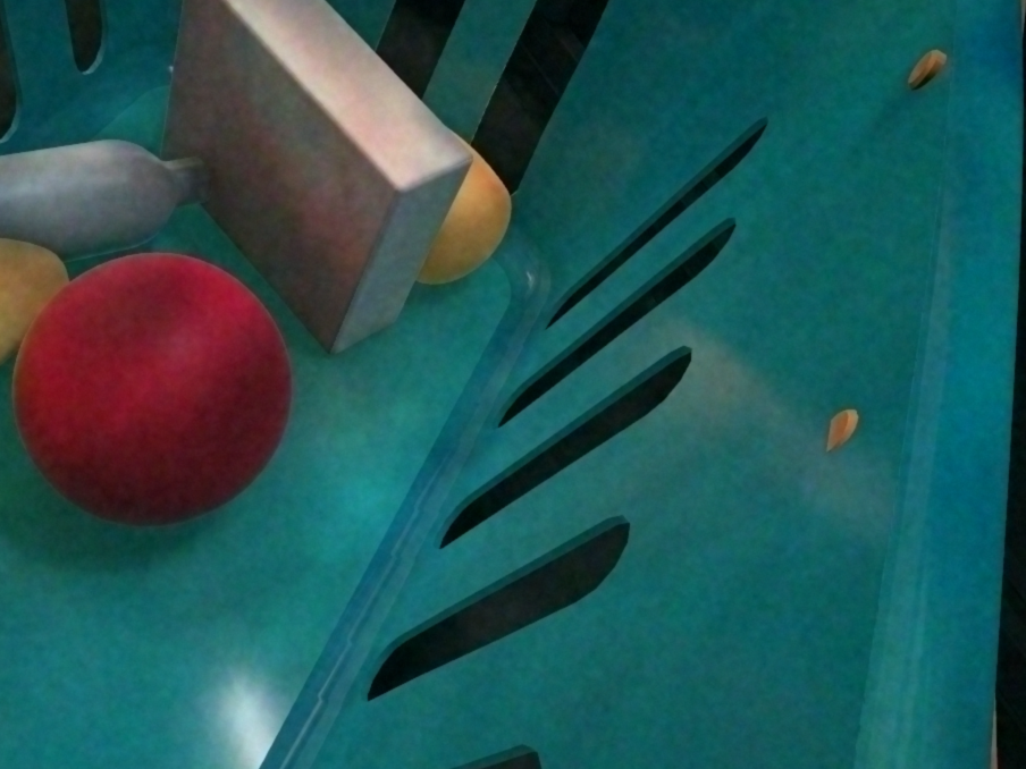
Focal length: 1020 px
Could you estimate how far the toy bottle seen at x=116, y=184 is from the camera?
Answer: 20.2cm
How wide does the hand have to open to take the white rectangular block seen at x=364, y=166?
Answer: 7.0cm
Range to the red fruit seen at x=154, y=354?
Answer: 15.6cm
